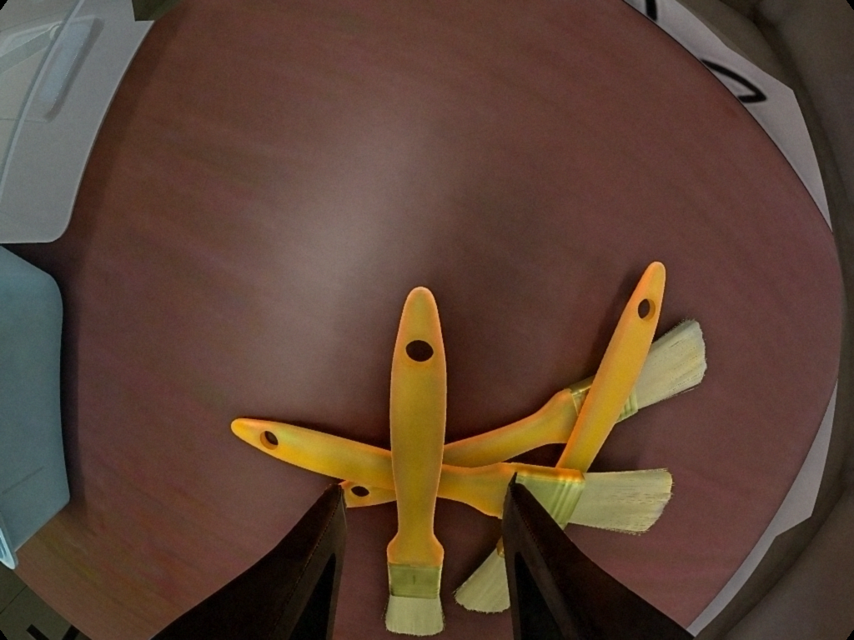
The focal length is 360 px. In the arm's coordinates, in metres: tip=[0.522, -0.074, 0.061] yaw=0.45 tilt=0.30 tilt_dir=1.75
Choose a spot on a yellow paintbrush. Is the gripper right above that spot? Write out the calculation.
Yellow paintbrush: pixel (427, 438)
Where the gripper would land: (422, 481)
Offset right in the image ≈ 0.001 m
Offset up in the image ≈ 0.016 m
Image right, in the arm's axes = (cos(yaw), sin(yaw)) = (cos(0.45), sin(0.45)) = (0.900, 0.435)
Image up, in the arm's axes = (-sin(yaw), cos(yaw)) = (-0.435, 0.900)
Move = offset right × image right + offset up × image up = 0.001 × (0.900, 0.435) + 0.016 × (-0.435, 0.900) = (-0.006, 0.015) m
New position = tip + move = (0.522, -0.074) + (-0.006, 0.015) = (0.516, -0.059) m
Distance to move = √((-0.006)² + 0.015²) = 0.016 m
Lined up (within 0.02 m)? 0.016 < 0.02, so yes
